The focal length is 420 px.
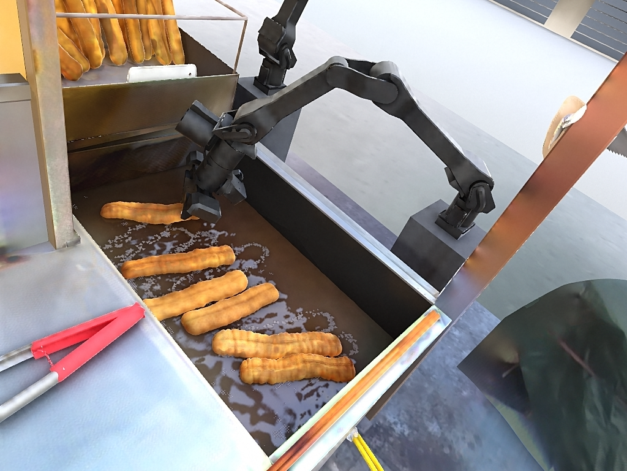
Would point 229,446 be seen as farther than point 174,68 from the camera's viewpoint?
No

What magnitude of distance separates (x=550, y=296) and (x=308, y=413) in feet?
3.910

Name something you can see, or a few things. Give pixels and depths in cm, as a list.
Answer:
- fried dough stick (165, 214): 86.1 cm
- long brown wooden stick (366, 384): 56.2 cm

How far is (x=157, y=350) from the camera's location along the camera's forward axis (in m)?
0.520

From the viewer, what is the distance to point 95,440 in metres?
0.429

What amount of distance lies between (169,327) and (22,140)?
1.178ft

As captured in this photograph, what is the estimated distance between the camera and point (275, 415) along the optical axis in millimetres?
651

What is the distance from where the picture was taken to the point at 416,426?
158.6 centimetres

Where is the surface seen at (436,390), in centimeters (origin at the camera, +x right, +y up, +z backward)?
(50.8, -63.9, -173.9)

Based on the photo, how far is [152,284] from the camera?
2.487 ft

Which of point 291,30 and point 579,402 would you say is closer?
point 291,30

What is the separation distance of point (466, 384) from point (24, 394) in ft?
5.743

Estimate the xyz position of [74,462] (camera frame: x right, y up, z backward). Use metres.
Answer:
(-0.233, -0.221, -0.410)

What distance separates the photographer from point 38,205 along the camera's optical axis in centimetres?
54.1

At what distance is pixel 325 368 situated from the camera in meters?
0.722

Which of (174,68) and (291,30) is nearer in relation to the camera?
(174,68)

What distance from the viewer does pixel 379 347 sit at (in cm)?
81.4

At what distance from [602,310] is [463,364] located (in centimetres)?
61.1
